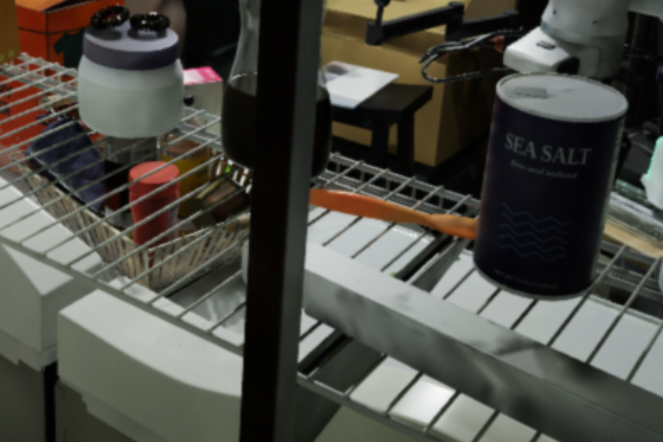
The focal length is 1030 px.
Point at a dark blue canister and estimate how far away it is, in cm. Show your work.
Position in the image: (573, 118)
Edges: (524, 297), (566, 73)
Size in the image = √((566 - 524)² + (297 - 73)²) = 228 px
Physical size ≈ 15.9 cm
Distance from the camera = focal length · physical size / size in the image = 1030 · 15.9 / 228 = 71.8 cm
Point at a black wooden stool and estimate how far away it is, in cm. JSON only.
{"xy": [381, 118], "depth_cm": 252.9}
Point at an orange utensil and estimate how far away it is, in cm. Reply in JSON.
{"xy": [324, 196], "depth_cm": 82.2}
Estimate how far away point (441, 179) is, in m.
2.961
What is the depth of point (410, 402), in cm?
84.6
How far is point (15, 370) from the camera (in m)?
1.185
